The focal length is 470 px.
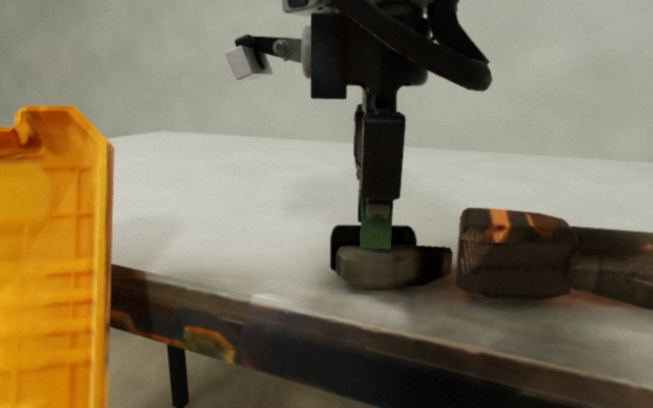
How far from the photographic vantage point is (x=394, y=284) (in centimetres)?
38.6

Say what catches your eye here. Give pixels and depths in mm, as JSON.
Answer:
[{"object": "angle grinder", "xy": [591, 256], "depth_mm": 345}]

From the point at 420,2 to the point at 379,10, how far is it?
0.080 meters

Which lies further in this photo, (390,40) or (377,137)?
(377,137)

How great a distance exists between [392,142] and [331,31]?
96 millimetres

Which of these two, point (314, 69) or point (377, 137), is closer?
point (377, 137)

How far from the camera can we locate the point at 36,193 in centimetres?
39.2

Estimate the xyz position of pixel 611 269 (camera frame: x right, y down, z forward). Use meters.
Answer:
(0.208, 0.048, 0.342)

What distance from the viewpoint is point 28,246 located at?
384mm

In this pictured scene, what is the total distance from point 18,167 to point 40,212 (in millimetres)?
43

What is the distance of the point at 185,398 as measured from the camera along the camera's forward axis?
5.825ft

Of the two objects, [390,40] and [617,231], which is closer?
[390,40]

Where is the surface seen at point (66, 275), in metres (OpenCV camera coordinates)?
(-0.212, 0.059, 0.383)

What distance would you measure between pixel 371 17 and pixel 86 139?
0.839 feet

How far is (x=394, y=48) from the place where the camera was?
262 mm

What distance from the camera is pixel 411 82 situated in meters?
0.337

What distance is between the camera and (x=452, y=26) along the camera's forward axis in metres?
0.321

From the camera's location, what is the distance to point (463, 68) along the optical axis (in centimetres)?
28.6
